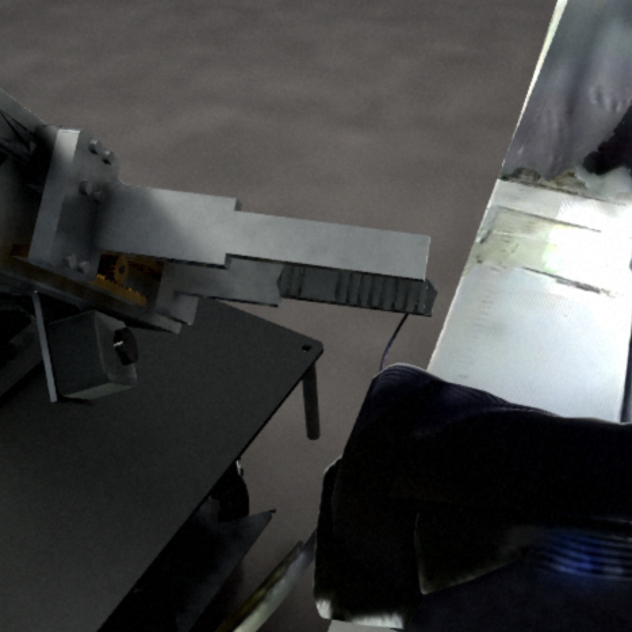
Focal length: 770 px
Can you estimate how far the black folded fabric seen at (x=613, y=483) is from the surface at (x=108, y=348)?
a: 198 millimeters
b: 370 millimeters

a

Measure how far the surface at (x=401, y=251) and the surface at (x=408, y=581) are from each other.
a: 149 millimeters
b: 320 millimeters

a

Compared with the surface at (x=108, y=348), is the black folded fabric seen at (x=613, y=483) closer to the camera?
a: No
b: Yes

a

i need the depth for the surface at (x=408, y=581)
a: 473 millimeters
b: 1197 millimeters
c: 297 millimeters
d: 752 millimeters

c

